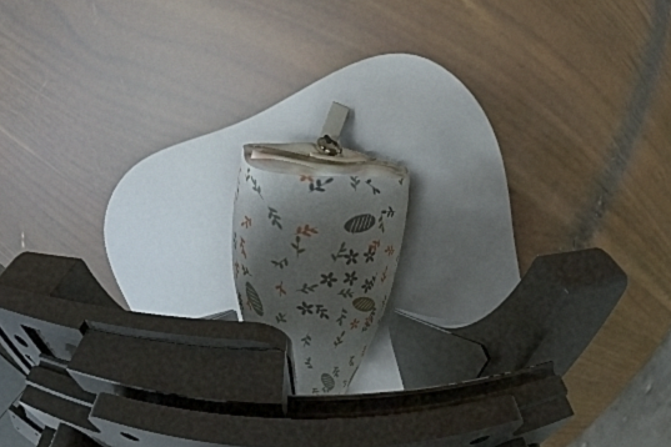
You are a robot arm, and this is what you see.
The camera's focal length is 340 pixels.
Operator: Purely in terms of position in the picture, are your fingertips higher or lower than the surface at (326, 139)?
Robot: lower
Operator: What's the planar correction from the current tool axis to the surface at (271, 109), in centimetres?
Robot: 1.7 left, 9.1 up
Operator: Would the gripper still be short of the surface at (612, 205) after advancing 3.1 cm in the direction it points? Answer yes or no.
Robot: no
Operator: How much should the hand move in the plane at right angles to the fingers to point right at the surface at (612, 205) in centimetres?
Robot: 18.4 right, 4.7 up
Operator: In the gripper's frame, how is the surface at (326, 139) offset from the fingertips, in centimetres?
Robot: 0.6 right, 8.7 up, 0.8 forward
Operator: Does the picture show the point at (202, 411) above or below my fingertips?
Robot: below
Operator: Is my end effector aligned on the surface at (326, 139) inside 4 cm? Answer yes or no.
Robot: no
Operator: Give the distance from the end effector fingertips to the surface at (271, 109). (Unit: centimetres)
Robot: 9.9
